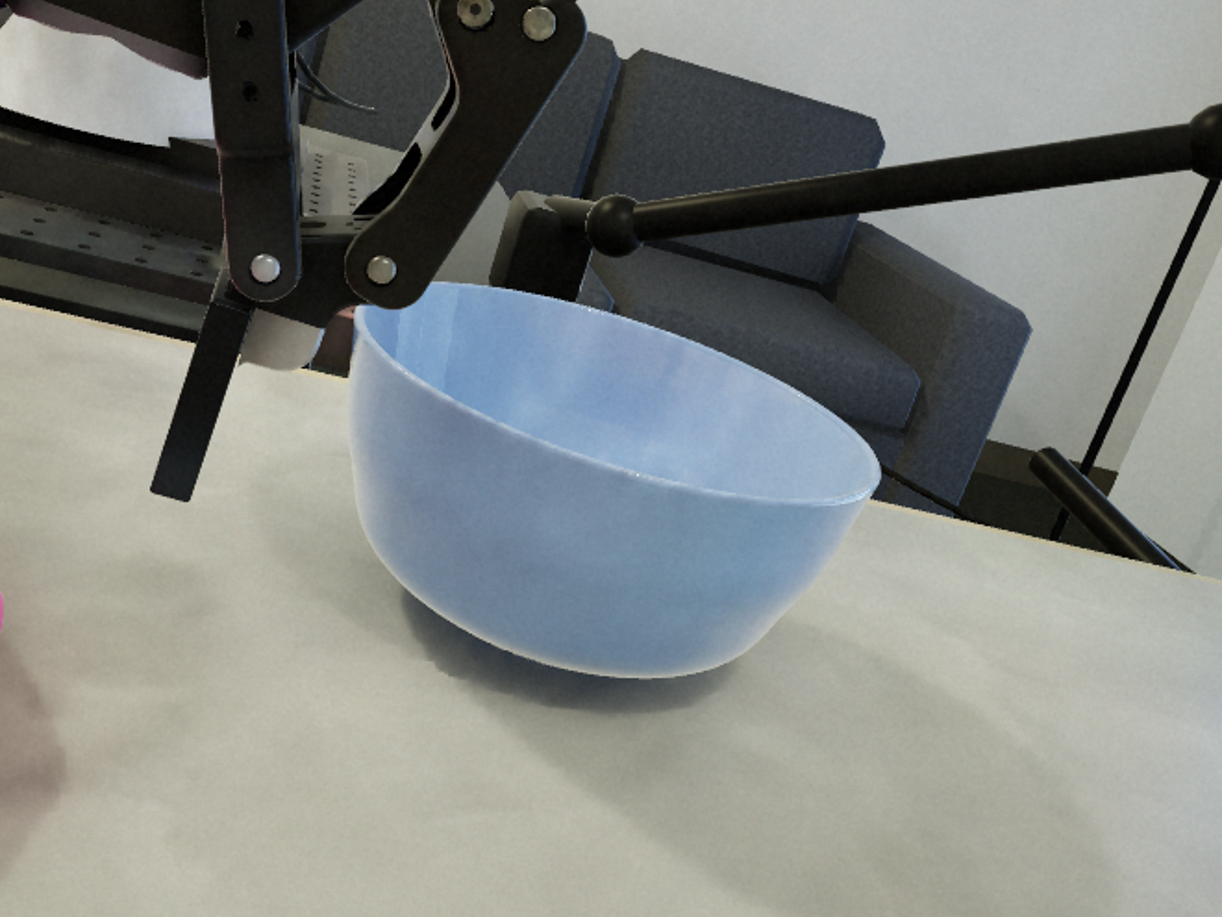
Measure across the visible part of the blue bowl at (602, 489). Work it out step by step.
Physical size: about 12.6 cm
Edges: (346, 411), (823, 570)
Size in pixels = sqrt((823 - 346)^2 + (570 - 411)^2) = 503 px
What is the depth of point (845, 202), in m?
0.663
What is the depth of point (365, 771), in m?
0.281
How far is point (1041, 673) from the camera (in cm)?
44.1
